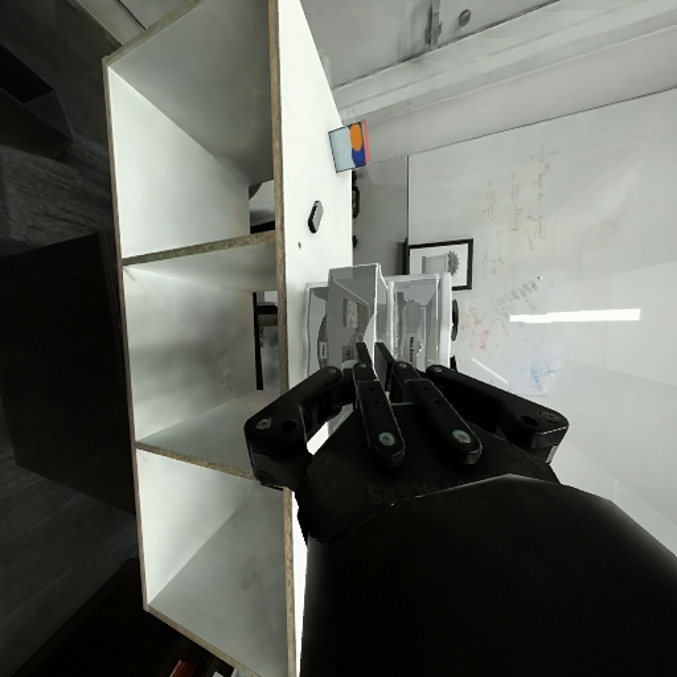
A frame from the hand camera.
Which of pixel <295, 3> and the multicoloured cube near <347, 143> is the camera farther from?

the multicoloured cube near <347, 143>

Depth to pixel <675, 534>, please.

38.1 inches

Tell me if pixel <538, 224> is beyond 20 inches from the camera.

yes

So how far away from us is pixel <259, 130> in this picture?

16.8 inches

